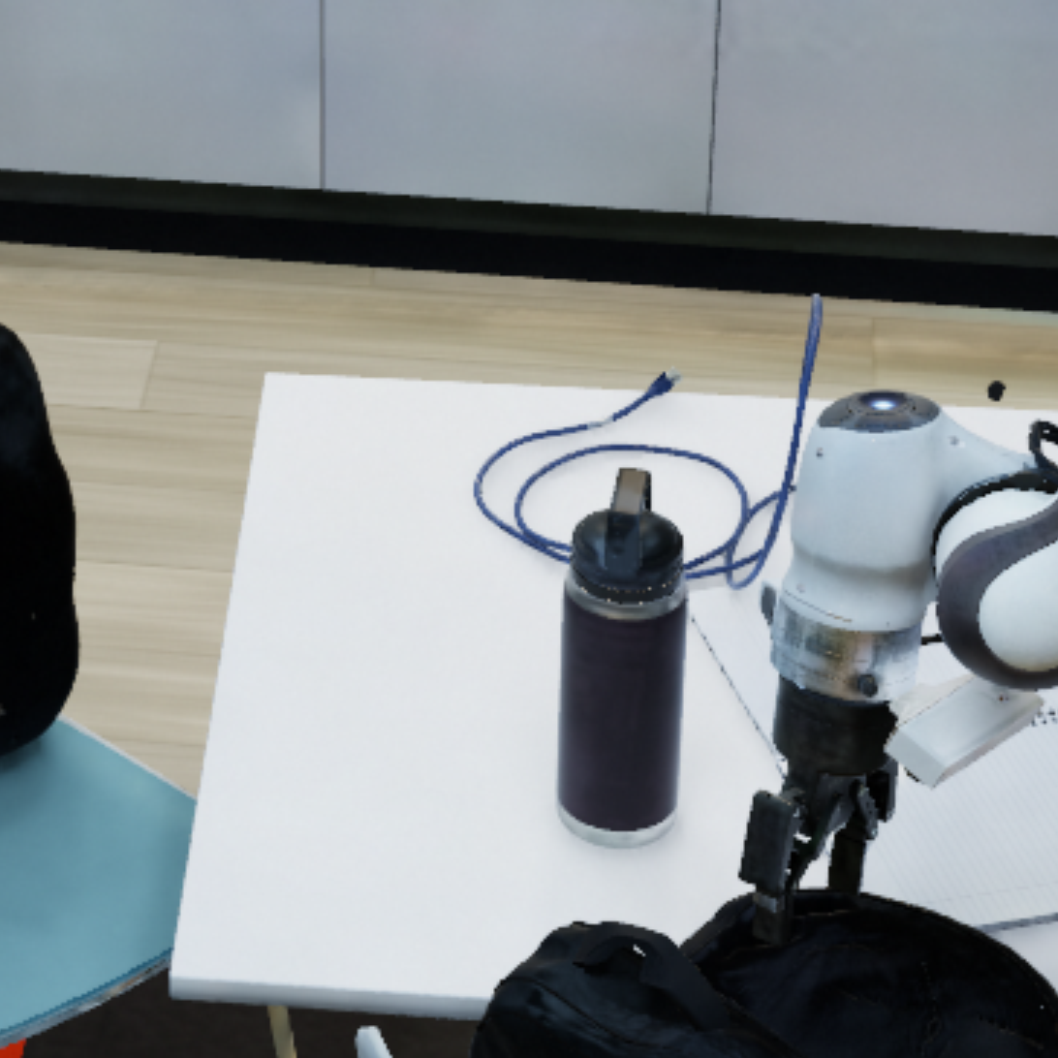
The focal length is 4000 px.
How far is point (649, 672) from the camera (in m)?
2.746
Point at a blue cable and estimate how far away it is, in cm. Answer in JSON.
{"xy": [815, 326], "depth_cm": 303.4}
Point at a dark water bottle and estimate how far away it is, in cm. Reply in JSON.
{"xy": [611, 693], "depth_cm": 275.4}
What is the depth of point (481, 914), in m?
2.765
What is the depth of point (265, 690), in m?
2.998
